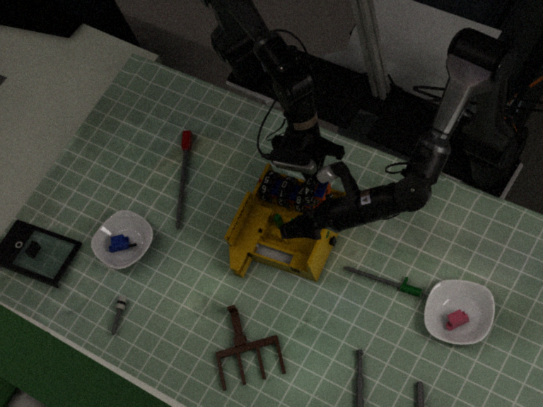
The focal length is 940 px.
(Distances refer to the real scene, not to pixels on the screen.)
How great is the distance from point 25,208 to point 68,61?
40.4 centimetres

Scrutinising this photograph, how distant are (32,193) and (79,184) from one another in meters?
0.113

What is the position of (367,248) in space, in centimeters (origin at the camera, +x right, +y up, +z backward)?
(19.2, -9.0, -189.0)

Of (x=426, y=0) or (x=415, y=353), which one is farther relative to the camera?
(x=426, y=0)

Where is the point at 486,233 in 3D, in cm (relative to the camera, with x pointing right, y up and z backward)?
(42.0, -5.9, -184.7)

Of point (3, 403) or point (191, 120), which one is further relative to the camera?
point (191, 120)

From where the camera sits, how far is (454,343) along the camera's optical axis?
172.9 cm

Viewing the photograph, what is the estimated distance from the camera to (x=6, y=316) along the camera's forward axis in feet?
3.417

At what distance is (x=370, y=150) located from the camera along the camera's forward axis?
1.992m

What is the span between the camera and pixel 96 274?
2.005 m

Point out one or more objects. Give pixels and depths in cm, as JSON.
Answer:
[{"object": "white square bowl", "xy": [454, 300], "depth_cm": 179.3}, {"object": "dial", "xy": [283, 198], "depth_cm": 191.7}, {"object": "cover", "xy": [41, 247], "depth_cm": 205.7}, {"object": "brown forked bar", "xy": [243, 343], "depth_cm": 184.1}, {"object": "white square dish", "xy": [100, 248], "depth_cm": 200.6}, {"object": "long thin rod", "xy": [407, 289], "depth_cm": 181.3}]

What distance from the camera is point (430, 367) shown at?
1750 millimetres

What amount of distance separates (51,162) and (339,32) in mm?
1267

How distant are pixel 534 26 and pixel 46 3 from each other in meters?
1.284

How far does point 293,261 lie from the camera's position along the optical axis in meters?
1.866

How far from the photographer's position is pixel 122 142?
2150 mm

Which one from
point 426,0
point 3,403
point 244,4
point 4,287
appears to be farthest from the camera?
point 426,0

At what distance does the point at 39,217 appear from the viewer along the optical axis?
2.105m
